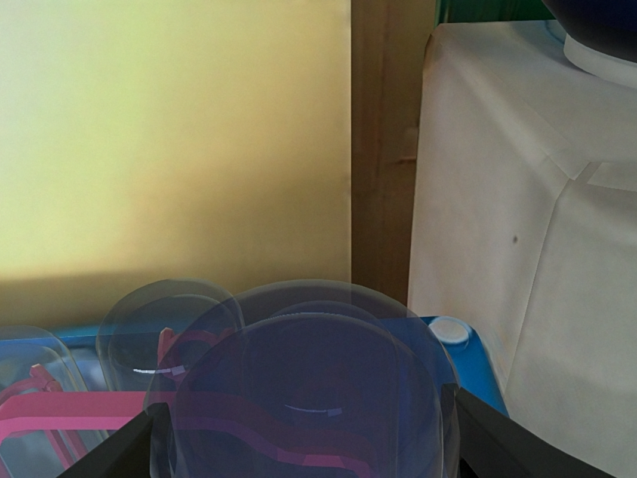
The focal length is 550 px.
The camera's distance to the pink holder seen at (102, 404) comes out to 0.169 m.
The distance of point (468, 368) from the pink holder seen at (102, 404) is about 0.192 m.
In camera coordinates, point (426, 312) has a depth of 0.555 m.
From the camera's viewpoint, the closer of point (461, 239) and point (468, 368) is point (468, 368).
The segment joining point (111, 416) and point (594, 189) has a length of 0.222 m.
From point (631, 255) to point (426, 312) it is 0.314 m.
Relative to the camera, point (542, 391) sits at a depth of 0.317 m.
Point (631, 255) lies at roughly 0.251 m from the camera.
